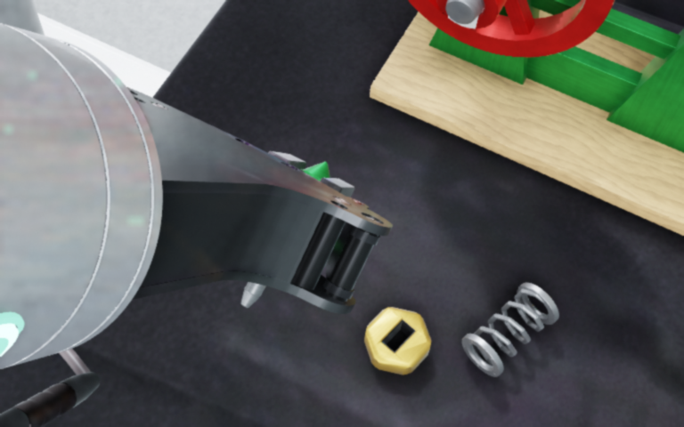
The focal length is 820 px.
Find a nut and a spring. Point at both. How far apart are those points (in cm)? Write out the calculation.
Nut: pixel (417, 350), depth ≈ 34.0 cm
Spring: pixel (545, 298), depth ≈ 34.3 cm
Difference in the image plane ≈ 5.8 cm
Depth difference = 34.3 − 34.0 = 0.3 cm
Total distance = √(difference in the image plane² + depth difference²) = √(5.8² + 0.3²) = 5.8 cm
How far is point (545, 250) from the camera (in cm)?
37.8
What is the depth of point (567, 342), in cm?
35.7
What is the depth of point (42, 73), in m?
0.116
